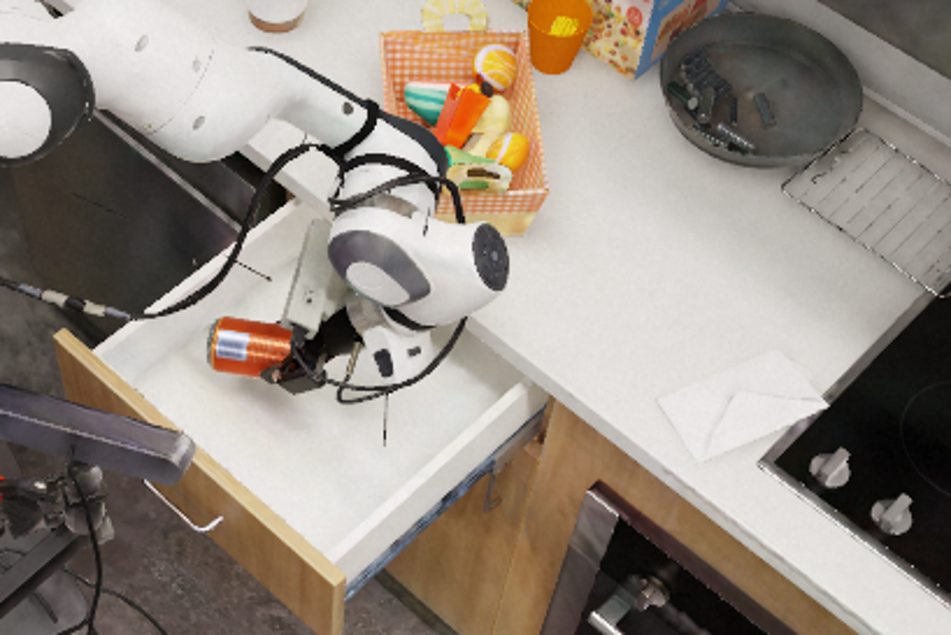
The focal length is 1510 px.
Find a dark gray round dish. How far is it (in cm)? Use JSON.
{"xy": [759, 61], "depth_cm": 189.9}
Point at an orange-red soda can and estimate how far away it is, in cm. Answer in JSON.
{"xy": [261, 338], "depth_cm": 171.1}
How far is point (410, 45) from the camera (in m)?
1.800
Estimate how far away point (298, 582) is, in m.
1.623
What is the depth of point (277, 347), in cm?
170.5
